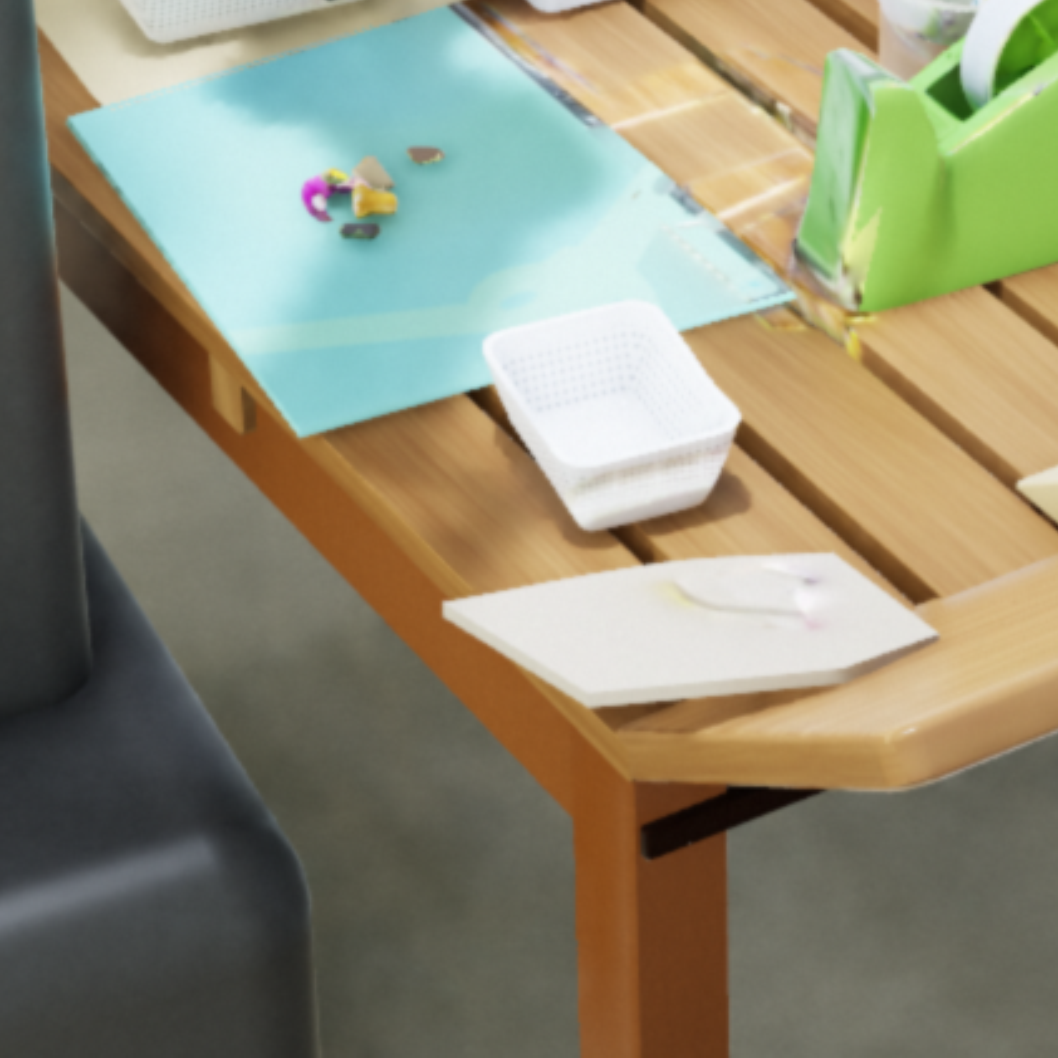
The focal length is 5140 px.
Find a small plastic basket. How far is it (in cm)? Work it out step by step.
Pixel: (647, 420)
Endpoints: (535, 459), (693, 355)
Span in pixels = √((693 - 535)² + (459 - 355)²) = 189 px
True span ≈ 7.9 cm
Depth = focal length · true span / span in pixels = 5140 · 7.9 / 189 = 214.8 cm
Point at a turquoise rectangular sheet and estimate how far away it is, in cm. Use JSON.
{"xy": [561, 232], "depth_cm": 223.3}
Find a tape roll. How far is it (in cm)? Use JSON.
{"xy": [953, 28], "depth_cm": 224.8}
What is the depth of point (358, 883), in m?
2.56
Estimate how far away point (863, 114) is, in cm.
214.2
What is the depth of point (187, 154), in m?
2.31
